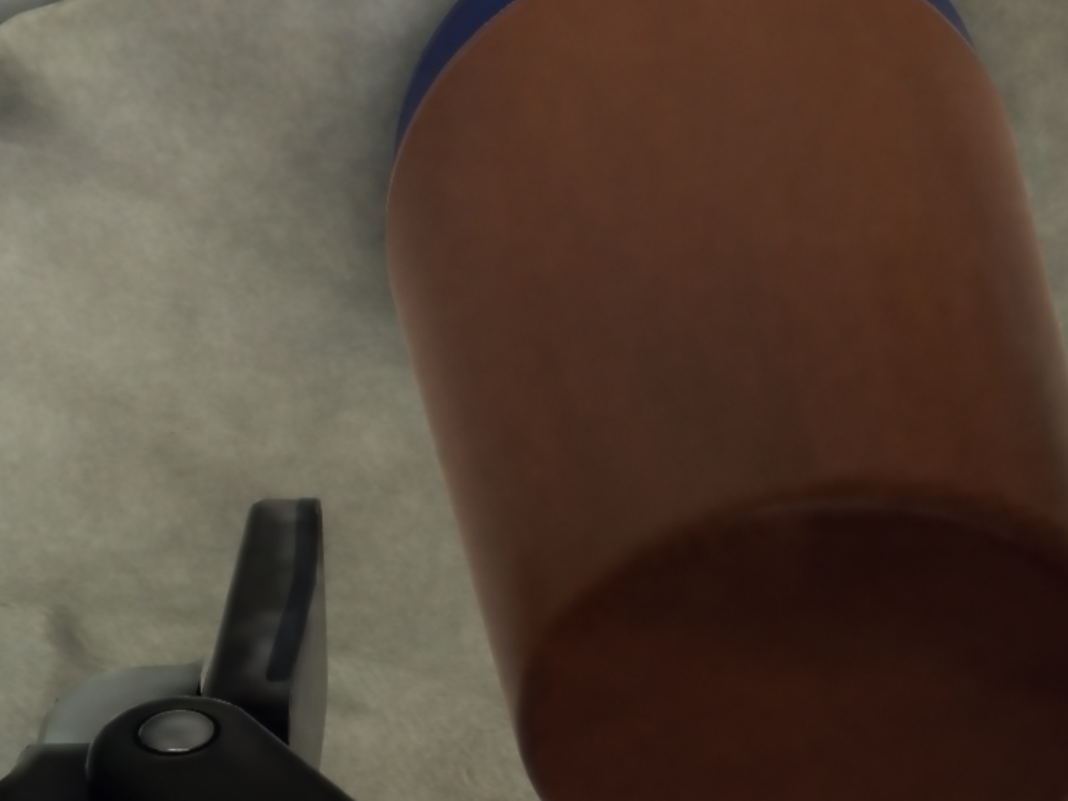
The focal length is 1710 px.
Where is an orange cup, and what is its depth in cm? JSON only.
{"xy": [928, 660], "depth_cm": 14.3}
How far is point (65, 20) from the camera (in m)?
0.21
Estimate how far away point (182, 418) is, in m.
0.25
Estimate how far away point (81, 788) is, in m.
0.12
